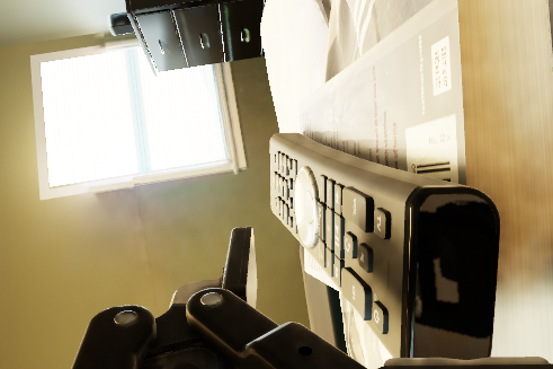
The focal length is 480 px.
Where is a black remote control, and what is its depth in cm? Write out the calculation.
Pixel: (369, 240)
Opposite edges: (359, 315), (404, 171)
Size in the image = sqrt((404 - 359)^2 + (315 - 171)^2) = 151 px
Actual size: about 4.5 cm
Depth = focal length * actual size / size in the image = 480 * 4.5 / 151 = 14.3 cm
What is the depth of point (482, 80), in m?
0.132
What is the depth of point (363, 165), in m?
0.161
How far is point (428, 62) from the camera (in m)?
0.148
